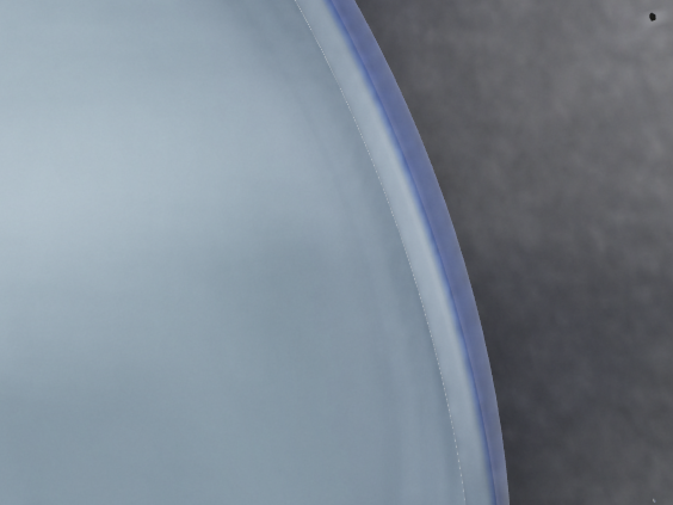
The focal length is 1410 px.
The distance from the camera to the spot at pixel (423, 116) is 7.1 inches.
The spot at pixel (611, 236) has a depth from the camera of 6.7 inches.
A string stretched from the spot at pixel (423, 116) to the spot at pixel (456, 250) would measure 2.4 inches.
